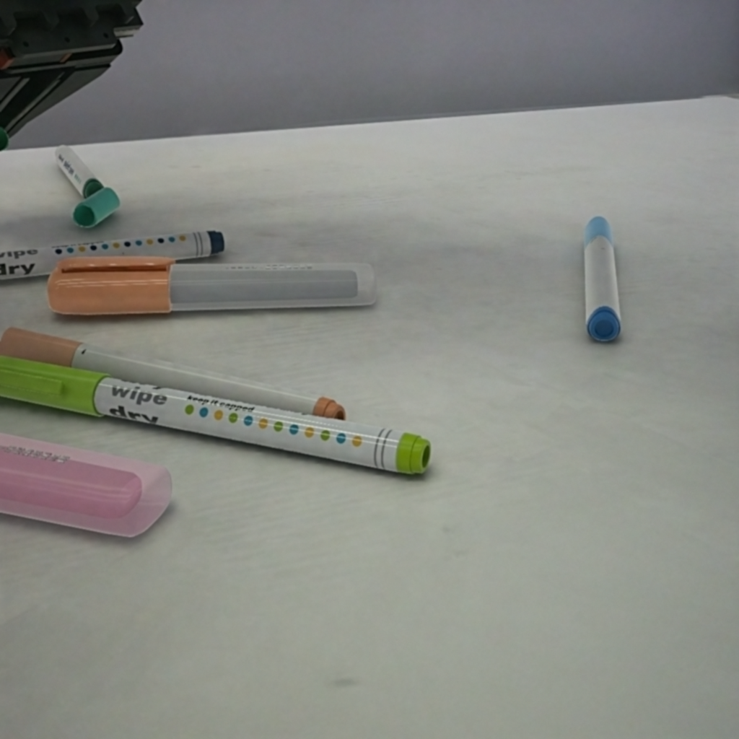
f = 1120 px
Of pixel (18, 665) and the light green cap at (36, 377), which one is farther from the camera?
The light green cap at (36, 377).
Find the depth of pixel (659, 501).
0.288 m.
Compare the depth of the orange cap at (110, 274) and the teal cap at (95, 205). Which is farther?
The teal cap.
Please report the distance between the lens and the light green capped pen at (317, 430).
0.304 m.
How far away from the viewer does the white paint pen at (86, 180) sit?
0.571 m.
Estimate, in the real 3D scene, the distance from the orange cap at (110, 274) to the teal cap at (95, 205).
0.129 m.
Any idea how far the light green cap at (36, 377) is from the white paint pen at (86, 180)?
0.262 m.
